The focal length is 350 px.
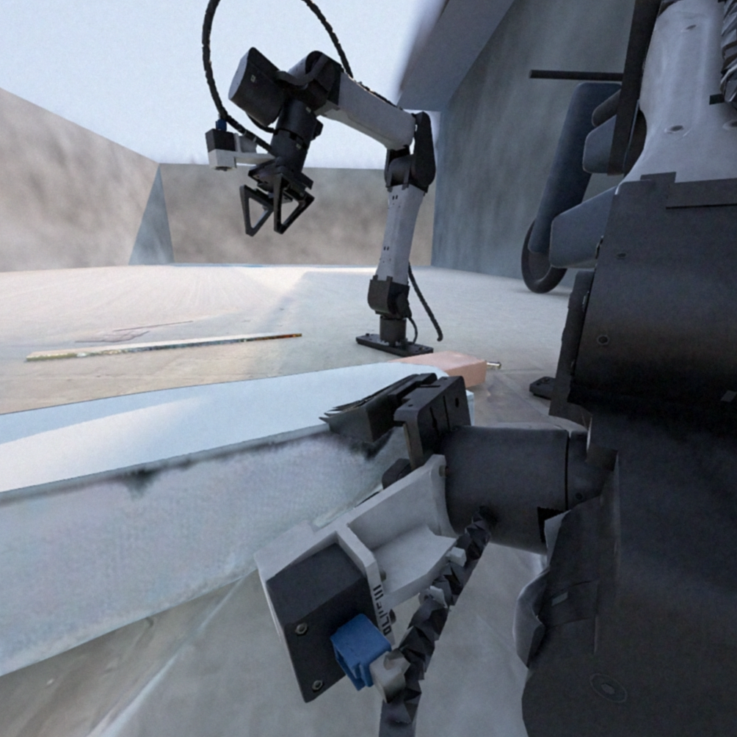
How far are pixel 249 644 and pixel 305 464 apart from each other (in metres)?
0.109

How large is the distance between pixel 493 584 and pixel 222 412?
0.732 ft

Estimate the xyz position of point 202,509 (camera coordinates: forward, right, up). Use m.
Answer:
(0.183, -0.087, -0.074)

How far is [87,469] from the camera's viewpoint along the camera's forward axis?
0.168 m

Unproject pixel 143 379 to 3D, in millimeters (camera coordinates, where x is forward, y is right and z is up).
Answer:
(615, -398, -20)

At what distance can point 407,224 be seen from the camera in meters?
0.726

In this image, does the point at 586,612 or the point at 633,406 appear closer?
the point at 586,612

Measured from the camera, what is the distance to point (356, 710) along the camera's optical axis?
172 millimetres

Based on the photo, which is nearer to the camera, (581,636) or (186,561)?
(581,636)

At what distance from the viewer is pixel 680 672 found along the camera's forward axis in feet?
0.195

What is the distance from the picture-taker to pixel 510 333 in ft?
3.284

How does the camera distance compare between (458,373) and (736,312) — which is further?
(458,373)

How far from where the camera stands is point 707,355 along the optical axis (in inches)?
3.92

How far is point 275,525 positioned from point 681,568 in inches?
7.37

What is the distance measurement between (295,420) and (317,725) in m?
0.150

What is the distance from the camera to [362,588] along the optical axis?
0.115 meters

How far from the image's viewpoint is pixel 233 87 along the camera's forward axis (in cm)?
49.5

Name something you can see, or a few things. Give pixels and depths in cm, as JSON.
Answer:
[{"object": "long beige strip", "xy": [252, 338], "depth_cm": 88.0}]
